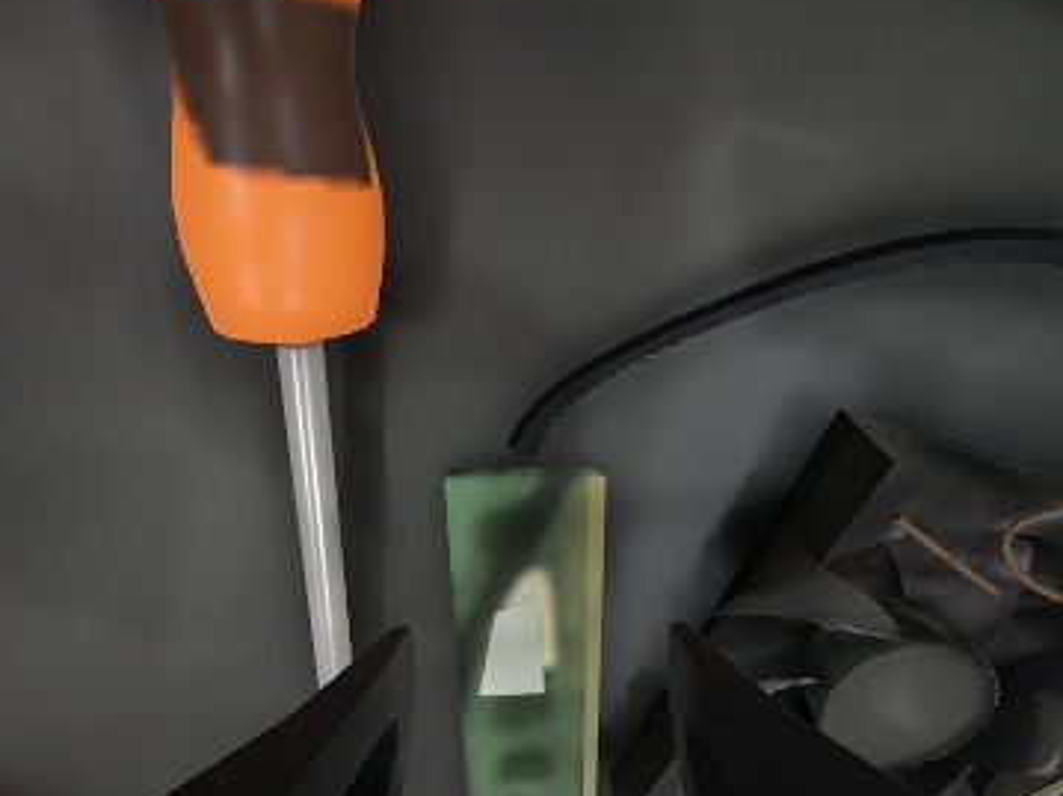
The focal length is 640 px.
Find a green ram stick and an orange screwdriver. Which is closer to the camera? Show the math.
Green ram stick: at (543, 785), depth ~ 14.9 cm
Orange screwdriver: at (291, 190), depth ~ 7.9 cm
Comparison: 7.9 < 14.9
Closer to the camera: orange screwdriver
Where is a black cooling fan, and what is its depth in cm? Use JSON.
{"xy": [931, 560], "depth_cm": 11.7}
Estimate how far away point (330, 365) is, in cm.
11.5
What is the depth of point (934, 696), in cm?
12.2
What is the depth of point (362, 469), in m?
0.12
